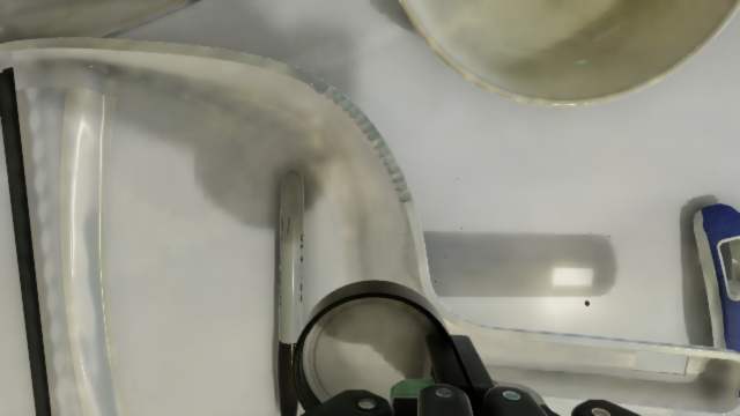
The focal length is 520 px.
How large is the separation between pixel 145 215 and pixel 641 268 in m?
0.25

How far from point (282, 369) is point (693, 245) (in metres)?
0.22

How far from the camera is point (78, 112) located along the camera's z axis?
0.24 m

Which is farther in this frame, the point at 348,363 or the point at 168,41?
the point at 168,41

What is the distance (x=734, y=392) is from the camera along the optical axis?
21.0cm

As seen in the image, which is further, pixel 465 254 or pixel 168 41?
pixel 465 254

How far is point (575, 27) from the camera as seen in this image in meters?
0.23

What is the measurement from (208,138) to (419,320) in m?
0.14

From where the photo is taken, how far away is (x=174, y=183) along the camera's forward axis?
9.91 inches

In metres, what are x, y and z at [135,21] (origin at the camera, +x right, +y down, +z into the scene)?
(-0.107, -0.085, 0.237)

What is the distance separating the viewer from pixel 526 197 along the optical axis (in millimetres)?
258

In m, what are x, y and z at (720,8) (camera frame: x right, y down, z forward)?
(0.131, -0.075, 0.193)

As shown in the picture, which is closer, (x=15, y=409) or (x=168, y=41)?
(x=168, y=41)

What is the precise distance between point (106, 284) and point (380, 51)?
7.09 inches

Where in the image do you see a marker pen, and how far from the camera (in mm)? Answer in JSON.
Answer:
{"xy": [294, 320], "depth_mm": 257}

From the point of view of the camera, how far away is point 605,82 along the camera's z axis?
0.21 metres

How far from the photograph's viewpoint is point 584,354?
224 mm

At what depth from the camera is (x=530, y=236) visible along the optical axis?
263 mm
